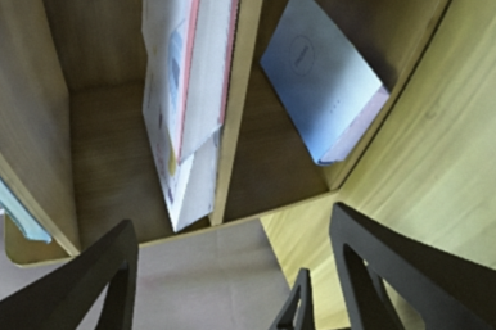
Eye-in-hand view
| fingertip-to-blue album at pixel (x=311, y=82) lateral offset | right by 0.09 meters |
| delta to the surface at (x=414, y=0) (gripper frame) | right by 0.15 meters; up by 0.07 meters; forward by 0.15 meters |
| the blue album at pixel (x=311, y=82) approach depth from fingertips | 0.23 meters |
